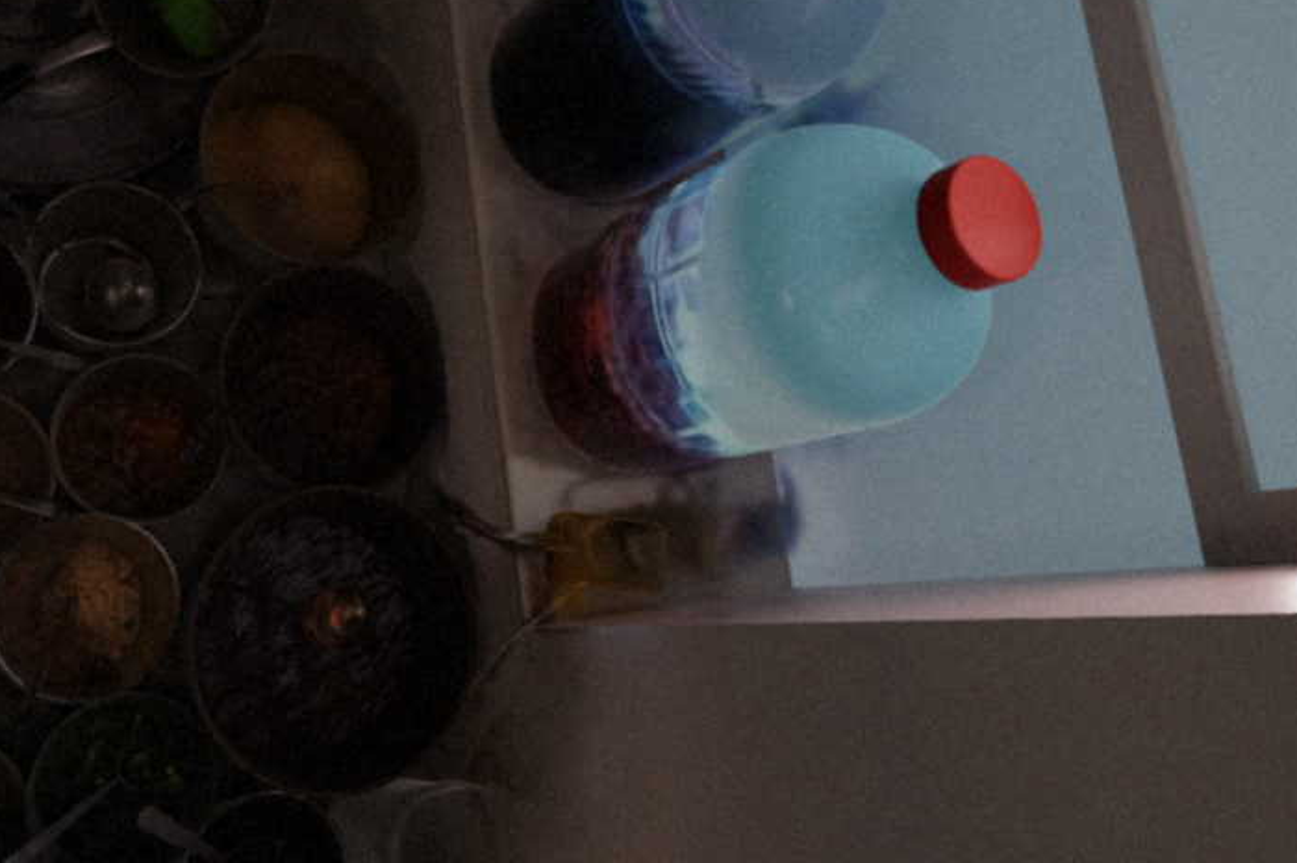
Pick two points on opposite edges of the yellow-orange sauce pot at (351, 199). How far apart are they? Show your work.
Real size ~ 19.5 cm
Opposite edges: (193, 175), (413, 140)
Apparent size = sqrt((413 - 193)**2 + (175 - 140)**2) = 223 px
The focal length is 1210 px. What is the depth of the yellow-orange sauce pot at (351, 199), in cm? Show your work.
Distance = focal length * real size / apparent size = 1210 * 19.5 / 223 = 105.8 cm
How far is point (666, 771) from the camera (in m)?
0.770
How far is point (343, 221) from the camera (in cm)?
112.8
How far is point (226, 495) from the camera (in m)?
1.054
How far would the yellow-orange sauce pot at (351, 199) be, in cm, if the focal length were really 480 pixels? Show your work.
Distance = focal length * real size / apparent size = 480 * 19.5 / 223 = 42.0 cm
